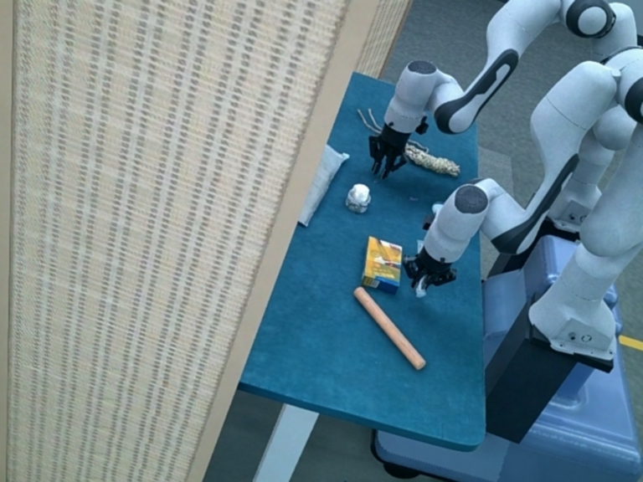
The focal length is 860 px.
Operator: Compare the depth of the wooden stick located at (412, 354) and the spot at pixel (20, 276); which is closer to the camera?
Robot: the spot at pixel (20, 276)
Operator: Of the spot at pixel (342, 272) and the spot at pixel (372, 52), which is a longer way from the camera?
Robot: the spot at pixel (372, 52)
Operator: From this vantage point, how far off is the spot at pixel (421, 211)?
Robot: 2.32 metres
